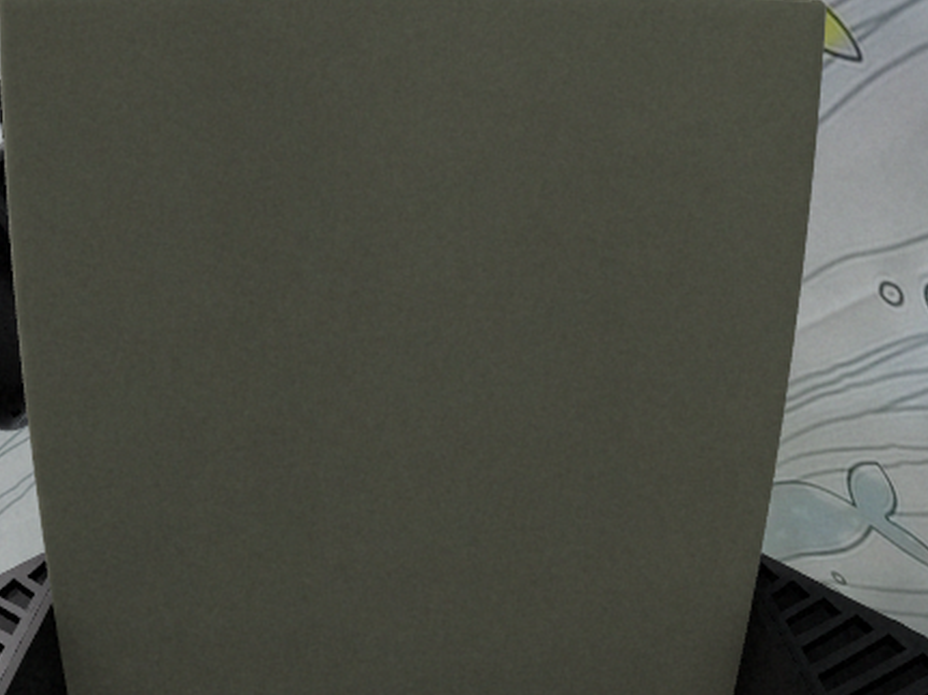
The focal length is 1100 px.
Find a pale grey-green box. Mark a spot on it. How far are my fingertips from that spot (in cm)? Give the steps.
Where the fingertips would meet: at (403, 610), depth: about 13.6 cm
Pale grey-green box: at (509, 592), depth: about 11.0 cm
Forward = object depth - fingertip depth = 11.0 - 13.6 = -2.6 cm
Right of the fingertips: about 1.1 cm
Down from the fingertips: about -1.0 cm
Distance = sqrt(forward^2 + right^2 + down^2) = sqrt((-2.6)^2 + 1.1^2 + (-1.0)^2) = 3.0 cm
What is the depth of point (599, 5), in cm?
9.4
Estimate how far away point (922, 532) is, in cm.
46.1
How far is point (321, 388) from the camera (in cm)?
10.4
